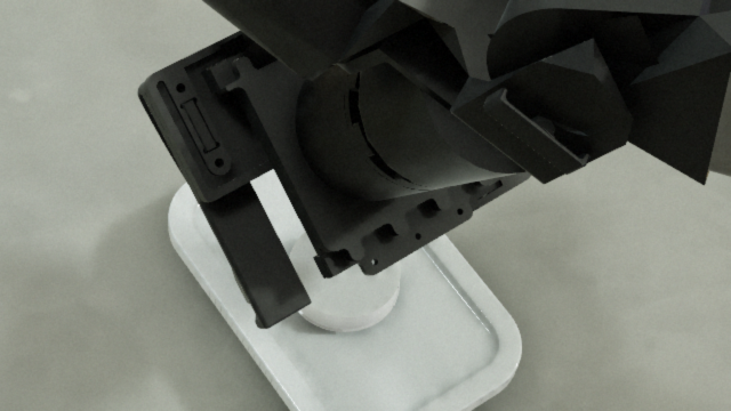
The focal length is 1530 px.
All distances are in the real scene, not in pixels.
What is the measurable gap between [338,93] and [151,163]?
251 millimetres

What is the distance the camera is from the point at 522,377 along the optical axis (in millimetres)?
701

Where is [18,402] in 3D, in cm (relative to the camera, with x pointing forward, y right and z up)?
(67.1, -15.2, -8.6)

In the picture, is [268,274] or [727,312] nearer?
[268,274]

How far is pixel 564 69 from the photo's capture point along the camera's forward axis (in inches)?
15.48

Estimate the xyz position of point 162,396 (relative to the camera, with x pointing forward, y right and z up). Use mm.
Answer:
(679, -90, -85)

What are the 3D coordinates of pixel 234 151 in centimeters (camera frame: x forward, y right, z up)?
(55.6, -4.7, 2.0)

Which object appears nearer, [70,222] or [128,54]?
[70,222]

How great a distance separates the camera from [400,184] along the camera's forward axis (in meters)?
0.509

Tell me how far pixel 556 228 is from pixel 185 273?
181 mm

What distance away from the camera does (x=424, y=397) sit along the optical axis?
65.8cm

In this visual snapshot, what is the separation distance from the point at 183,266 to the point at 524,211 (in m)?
0.168

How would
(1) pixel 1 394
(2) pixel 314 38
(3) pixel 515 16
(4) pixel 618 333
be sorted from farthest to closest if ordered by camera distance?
(4) pixel 618 333
(1) pixel 1 394
(2) pixel 314 38
(3) pixel 515 16

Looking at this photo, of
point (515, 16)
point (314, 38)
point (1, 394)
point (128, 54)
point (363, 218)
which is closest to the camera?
point (515, 16)

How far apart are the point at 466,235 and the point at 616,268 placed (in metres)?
0.074

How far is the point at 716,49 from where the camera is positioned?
1.243 feet

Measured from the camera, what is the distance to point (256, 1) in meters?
0.443

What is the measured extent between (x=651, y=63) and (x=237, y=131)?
203 millimetres

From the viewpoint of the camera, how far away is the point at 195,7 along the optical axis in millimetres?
794

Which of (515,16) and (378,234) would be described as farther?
(378,234)

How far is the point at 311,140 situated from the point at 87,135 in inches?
9.53

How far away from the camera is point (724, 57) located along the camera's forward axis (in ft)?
1.239

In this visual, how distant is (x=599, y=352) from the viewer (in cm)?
71.2
